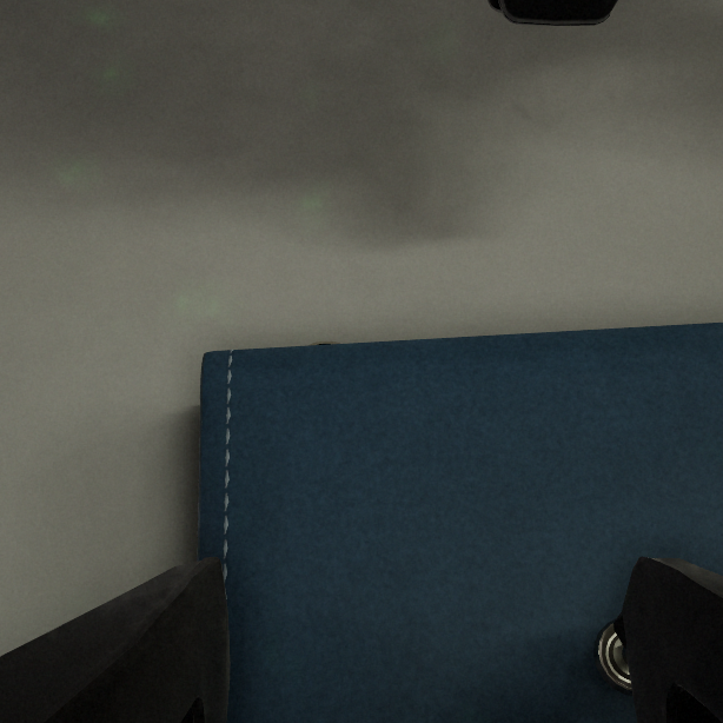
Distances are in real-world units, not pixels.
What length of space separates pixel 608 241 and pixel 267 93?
73mm

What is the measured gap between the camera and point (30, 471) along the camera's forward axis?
138 millimetres

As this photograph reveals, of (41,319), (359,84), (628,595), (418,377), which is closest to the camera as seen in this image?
(628,595)

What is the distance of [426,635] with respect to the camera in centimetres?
10.6

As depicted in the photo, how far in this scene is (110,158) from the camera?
6.69 inches

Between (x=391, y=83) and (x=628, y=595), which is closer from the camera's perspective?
(x=628, y=595)

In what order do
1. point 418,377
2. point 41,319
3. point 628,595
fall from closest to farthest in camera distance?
point 628,595 < point 418,377 < point 41,319

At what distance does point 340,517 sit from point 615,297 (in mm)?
68

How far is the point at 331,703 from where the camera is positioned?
10.2cm

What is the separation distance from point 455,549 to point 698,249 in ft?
0.259

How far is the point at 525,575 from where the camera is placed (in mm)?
110

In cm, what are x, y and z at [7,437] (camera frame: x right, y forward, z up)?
(-5.6, 14.1, -1.2)

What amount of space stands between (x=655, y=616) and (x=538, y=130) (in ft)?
0.363

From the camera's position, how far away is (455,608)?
10.8 cm

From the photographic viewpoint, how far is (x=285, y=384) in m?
0.124

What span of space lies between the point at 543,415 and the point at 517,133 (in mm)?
72

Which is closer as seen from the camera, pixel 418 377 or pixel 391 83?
pixel 418 377

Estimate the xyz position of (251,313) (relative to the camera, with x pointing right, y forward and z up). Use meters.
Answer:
(-0.019, 0.152, 0.008)

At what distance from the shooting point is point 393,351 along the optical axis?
5.01 inches

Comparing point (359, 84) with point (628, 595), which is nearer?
point (628, 595)

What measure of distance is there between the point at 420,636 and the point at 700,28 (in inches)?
5.62

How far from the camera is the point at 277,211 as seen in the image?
0.534 ft

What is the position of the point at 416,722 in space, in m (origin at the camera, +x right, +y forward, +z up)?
(0.006, 0.101, -0.041)
